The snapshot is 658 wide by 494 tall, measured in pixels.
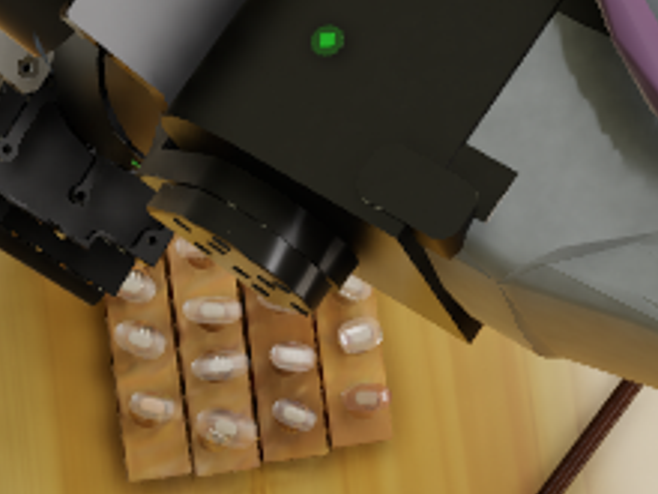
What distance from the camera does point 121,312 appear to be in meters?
0.683

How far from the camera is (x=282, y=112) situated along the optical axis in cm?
35.7

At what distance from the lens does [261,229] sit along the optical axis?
0.366m

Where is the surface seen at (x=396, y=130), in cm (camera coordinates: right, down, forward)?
(1.1, -2.0, 35.0)

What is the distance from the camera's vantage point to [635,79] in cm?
33.2

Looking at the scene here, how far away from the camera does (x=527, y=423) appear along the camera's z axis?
706mm

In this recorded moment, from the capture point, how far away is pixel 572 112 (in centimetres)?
34.2

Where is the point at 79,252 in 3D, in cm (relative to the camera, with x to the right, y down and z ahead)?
(-6.7, 0.2, 55.3)

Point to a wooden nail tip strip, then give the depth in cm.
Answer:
[139,345], 66.0 cm

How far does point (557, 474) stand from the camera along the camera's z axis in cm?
69.8

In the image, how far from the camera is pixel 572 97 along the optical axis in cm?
34.3
